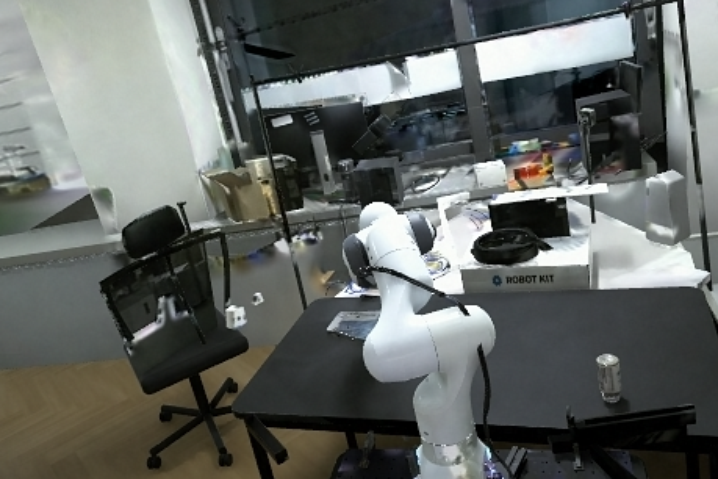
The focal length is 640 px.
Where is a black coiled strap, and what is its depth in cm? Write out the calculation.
Position in the image: (502, 243)
Edge pixels: (472, 247), (551, 247)
Span in pixels = 551 - 472 = 79 px
True span ≈ 26.5 cm
Distance = focal length · true span / span in pixels = 640 · 26.5 / 79 = 214.7 cm
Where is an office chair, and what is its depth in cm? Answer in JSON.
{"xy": [171, 288], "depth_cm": 278.5}
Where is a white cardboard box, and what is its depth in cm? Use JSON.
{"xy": [567, 257], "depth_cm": 212.6}
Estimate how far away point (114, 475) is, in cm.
290.9
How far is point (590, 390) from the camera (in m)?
1.599
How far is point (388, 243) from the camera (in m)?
1.341
